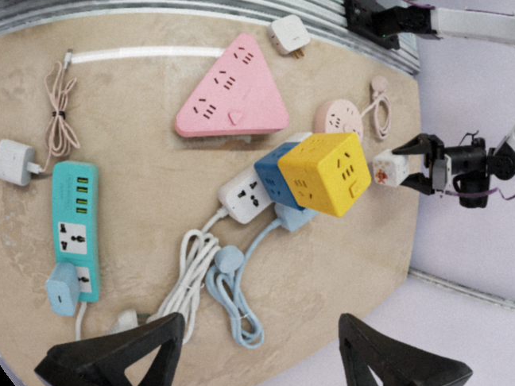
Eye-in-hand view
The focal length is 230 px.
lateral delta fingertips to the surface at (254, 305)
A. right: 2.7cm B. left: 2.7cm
B
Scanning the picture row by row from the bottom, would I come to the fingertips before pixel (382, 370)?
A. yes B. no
B
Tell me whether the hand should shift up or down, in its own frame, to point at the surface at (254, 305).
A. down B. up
A
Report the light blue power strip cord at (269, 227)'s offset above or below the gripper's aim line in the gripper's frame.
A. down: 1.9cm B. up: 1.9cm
A
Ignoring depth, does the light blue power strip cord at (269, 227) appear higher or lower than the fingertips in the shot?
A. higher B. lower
A
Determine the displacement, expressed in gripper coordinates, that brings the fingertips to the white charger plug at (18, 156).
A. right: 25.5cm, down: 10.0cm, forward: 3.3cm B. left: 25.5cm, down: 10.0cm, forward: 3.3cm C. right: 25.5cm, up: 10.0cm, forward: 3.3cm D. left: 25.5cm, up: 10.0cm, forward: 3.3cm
D
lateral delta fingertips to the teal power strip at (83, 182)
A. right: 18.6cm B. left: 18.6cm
B
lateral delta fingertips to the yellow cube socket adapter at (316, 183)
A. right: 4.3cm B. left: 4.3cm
A
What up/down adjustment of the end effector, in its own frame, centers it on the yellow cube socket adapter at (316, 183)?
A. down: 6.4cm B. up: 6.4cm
B
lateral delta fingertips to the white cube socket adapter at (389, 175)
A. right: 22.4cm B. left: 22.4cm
A
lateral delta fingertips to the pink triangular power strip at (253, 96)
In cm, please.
left: 1.7cm
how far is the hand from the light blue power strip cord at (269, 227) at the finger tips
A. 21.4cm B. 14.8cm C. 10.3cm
A
